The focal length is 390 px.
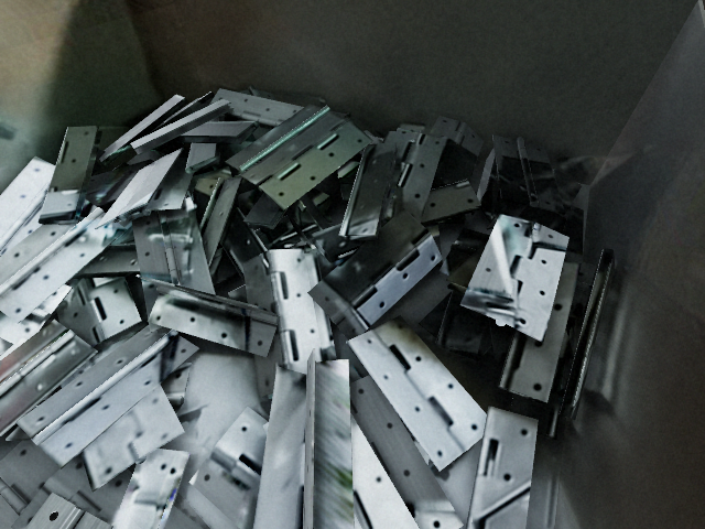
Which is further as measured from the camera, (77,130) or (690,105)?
(77,130)

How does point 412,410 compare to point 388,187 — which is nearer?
point 412,410

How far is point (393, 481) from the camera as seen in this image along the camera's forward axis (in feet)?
0.94

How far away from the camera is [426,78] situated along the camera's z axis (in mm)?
479

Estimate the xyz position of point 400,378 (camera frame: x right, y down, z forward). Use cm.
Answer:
(4.1, 9.8, 33.7)

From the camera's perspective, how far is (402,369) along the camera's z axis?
1.127 ft

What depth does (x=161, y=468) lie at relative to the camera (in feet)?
0.97

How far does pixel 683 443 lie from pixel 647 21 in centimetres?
37.6

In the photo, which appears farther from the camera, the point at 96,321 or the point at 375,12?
the point at 375,12

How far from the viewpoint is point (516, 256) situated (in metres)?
0.34

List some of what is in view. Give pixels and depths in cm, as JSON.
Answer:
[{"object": "steel hinge", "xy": [367, 468], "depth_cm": 28.1}]

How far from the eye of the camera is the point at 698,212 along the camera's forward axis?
0.724 feet

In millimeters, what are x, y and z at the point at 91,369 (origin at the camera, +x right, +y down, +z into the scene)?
(-230, 93, 345)

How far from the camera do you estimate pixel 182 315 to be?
362 millimetres

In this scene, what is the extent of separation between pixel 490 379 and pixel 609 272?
0.13 meters

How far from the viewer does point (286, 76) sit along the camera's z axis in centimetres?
55.9

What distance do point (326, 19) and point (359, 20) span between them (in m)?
0.04

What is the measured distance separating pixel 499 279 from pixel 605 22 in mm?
273
